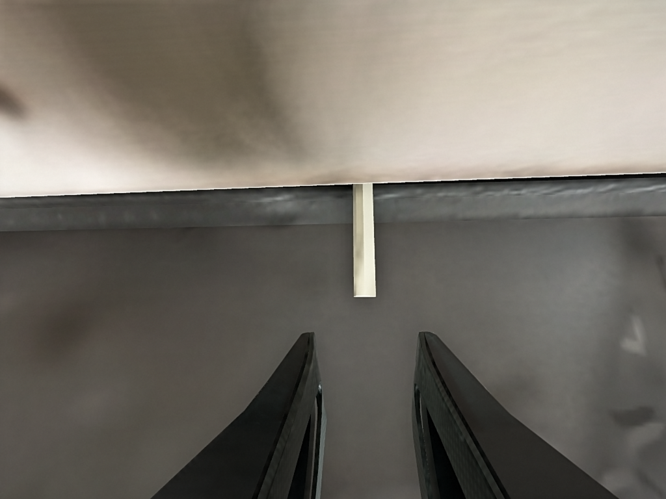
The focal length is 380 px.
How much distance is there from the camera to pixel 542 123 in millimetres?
114

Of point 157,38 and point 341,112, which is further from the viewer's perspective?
point 341,112

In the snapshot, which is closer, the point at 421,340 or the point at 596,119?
the point at 421,340

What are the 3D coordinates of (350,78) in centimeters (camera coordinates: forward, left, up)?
(10.0, -0.4, 4.5)

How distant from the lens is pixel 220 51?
3.64 inches

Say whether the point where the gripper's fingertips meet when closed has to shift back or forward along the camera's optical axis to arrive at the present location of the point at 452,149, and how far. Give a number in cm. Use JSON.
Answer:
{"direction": "forward", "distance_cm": 2.6}

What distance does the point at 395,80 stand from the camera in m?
0.100

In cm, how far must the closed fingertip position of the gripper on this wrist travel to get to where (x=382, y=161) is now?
6.5

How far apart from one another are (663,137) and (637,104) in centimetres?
2.2

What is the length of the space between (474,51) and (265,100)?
0.055 m

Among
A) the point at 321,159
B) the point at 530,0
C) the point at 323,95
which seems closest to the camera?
the point at 530,0

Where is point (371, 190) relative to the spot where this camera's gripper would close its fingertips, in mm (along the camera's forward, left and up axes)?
(49, -7, 49)

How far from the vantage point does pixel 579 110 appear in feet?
0.360

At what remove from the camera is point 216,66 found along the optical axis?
96mm

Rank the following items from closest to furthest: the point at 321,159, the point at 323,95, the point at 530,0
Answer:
the point at 530,0
the point at 323,95
the point at 321,159

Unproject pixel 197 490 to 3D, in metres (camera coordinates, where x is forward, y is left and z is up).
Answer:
(0.047, 0.017, -0.030)

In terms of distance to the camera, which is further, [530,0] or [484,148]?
[484,148]

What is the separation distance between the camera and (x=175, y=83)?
101 millimetres

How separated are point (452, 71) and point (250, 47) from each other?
5.1 centimetres

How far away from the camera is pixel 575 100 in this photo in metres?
0.106

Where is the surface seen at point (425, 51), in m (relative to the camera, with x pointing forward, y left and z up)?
(0.093, -0.022, 0.048)

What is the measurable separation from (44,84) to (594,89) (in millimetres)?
146

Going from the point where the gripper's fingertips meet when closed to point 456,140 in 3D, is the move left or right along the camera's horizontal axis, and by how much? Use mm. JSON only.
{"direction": "right", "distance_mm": 31}

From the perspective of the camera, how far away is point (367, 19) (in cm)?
8.6

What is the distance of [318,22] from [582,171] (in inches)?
4.17

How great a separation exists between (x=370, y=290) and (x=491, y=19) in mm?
83

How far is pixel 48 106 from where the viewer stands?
10.7cm
